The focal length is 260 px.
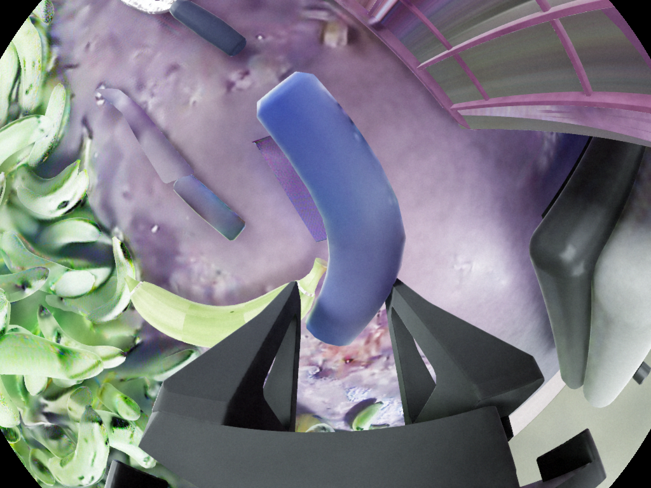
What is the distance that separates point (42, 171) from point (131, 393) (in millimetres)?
260

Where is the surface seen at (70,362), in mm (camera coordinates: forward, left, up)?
(105, 183, -85)

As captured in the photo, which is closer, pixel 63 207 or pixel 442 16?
pixel 442 16

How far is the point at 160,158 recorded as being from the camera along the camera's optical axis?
170 millimetres

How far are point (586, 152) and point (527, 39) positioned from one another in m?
0.194

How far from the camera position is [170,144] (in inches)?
6.74

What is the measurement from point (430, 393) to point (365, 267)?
5.6 centimetres

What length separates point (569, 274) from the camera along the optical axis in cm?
13.9

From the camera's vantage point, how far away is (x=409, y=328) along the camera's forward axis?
3.07 inches

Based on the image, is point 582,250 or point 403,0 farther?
point 582,250

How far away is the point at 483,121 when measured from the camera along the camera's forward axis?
15.7 centimetres

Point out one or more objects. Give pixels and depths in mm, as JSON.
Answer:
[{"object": "peeler", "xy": [198, 23], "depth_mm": 129}, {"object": "blue curved handle", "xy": [360, 239], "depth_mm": 79}, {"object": "pink-purple crate", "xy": [562, 103], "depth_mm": 72}, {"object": "knife", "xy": [157, 152], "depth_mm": 168}]

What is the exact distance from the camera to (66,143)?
0.151 metres

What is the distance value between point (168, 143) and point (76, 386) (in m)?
0.246

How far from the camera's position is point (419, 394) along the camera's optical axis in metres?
0.082

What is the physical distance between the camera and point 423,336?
0.214 ft

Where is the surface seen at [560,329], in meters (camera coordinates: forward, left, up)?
(0.204, -0.279, -0.102)

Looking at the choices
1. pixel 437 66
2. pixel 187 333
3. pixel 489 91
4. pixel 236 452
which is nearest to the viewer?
pixel 236 452
